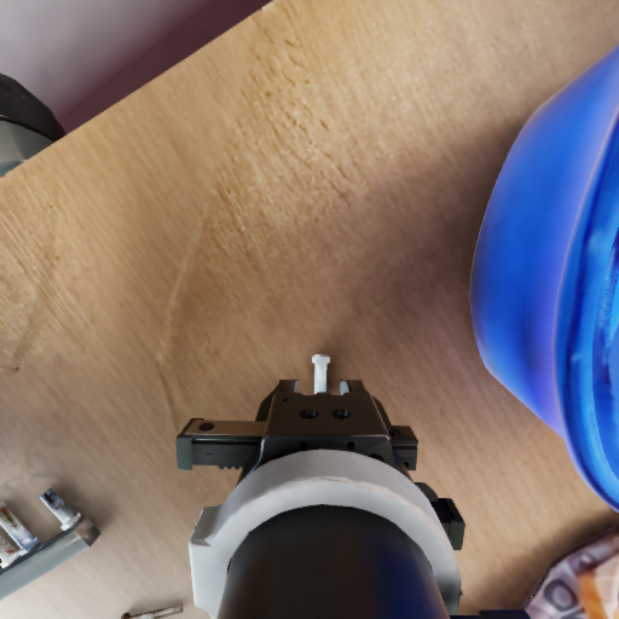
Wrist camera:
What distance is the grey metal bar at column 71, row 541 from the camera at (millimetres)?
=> 209 millimeters
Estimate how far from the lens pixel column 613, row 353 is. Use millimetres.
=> 188 millimeters
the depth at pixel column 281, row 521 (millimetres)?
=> 64 millimeters
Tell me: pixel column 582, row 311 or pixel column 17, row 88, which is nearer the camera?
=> Pixel column 582, row 311
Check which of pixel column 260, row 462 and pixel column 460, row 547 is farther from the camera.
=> Pixel column 460, row 547
